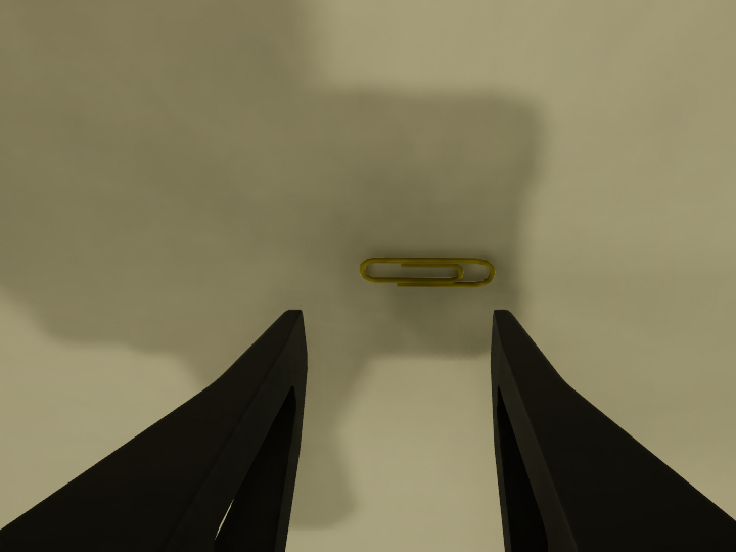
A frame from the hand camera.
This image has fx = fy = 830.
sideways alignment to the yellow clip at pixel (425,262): right by 0.2 in
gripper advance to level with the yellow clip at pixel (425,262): 0.8 in
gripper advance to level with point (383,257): 0.8 in
